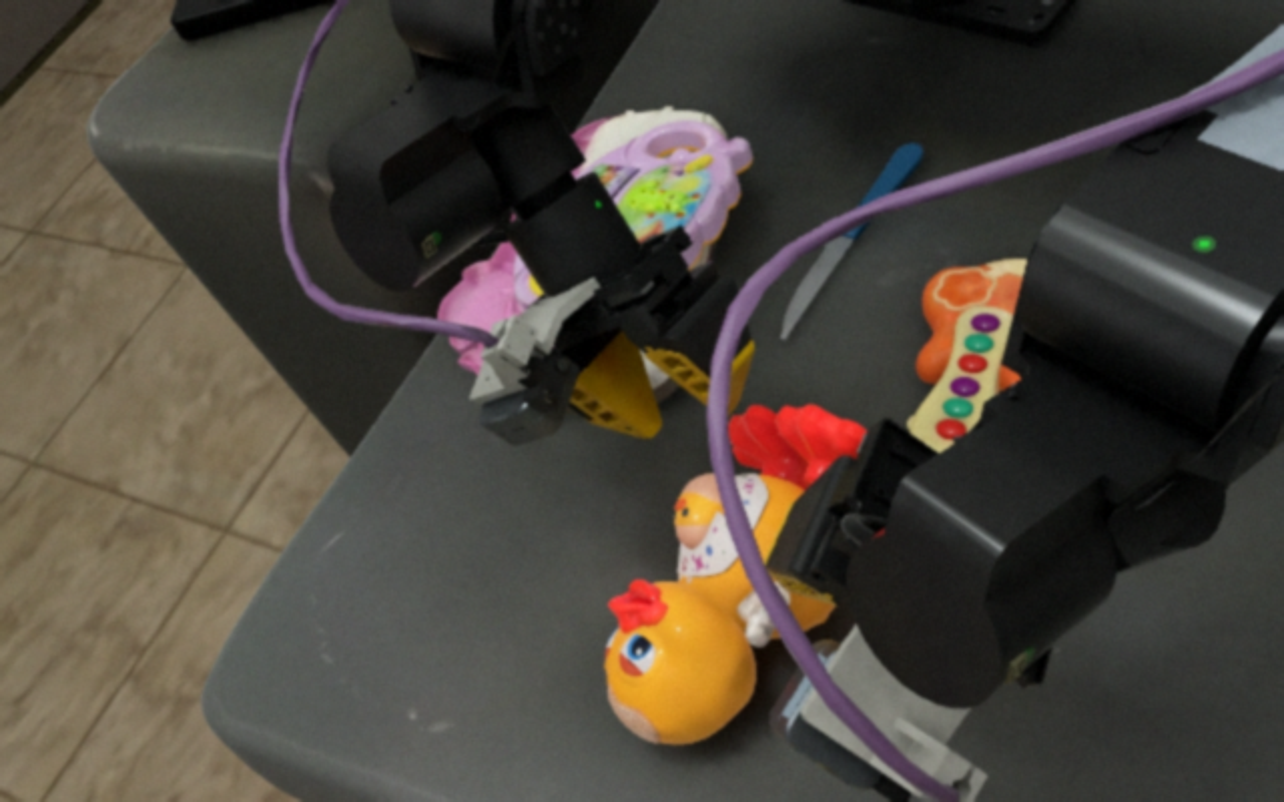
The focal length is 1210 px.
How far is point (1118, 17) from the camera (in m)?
0.92
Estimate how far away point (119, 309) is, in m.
1.74
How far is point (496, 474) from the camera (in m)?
0.82
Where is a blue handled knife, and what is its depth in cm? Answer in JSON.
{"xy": [837, 249], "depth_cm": 84.8}
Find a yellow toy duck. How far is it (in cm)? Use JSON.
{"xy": [695, 670], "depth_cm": 61.1}
